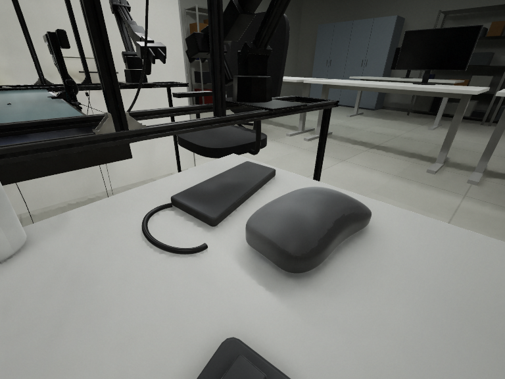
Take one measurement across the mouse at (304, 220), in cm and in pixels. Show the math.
Physical size ≈ 5.7 cm
Endpoints: (283, 195), (331, 253)
Size in the image = sqrt((331 - 283)^2 + (253 - 195)^2) = 75 px
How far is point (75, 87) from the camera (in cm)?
82.6
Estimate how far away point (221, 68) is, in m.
0.46
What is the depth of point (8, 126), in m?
0.41
